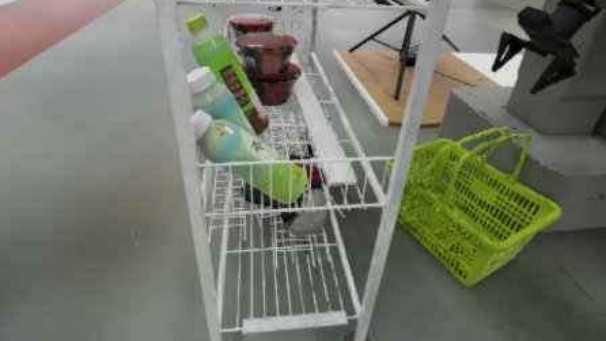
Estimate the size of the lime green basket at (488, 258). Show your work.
True size ≈ 35.7 cm
Edges: (420, 241), (529, 145)
Size in the image = √((529 - 420)² + (241 - 145)²) = 145 px
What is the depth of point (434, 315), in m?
0.731
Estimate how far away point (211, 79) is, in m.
0.424
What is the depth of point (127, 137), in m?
1.257
